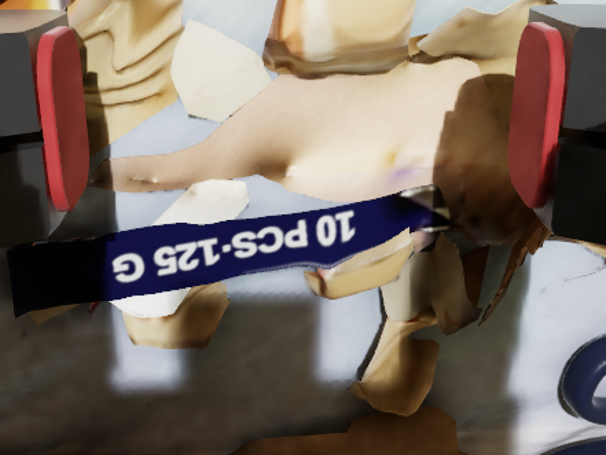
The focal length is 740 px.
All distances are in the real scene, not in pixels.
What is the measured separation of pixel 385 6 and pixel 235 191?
6.4 cm

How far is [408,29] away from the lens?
0.603ft

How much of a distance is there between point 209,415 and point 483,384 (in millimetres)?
102

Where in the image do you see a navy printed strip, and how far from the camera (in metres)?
[62,265], 0.197 metres

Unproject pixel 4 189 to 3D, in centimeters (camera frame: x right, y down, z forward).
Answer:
(-5.3, -0.7, 12.9)

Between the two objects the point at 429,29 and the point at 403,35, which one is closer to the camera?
the point at 403,35

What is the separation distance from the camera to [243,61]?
19.1cm

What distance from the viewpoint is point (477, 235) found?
0.803 ft

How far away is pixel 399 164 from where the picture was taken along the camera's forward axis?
0.727 ft

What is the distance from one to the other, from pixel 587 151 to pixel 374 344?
0.448 ft

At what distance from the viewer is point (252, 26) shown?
0.191 m

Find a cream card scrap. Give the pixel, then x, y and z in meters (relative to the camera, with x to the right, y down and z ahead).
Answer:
(226, 85), at (-0.020, -0.037, 0.192)

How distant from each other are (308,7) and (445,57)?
0.176 feet

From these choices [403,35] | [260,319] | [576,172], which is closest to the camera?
[576,172]

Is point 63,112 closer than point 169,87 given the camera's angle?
Yes

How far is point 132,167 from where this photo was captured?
19.4 cm

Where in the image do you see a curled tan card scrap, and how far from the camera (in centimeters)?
[364,272], 22.3 centimeters

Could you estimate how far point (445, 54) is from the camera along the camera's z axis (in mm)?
206

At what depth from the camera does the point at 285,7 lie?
17.3 centimetres

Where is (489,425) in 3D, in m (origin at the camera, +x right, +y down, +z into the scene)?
(0.073, 0.077, 0.294)
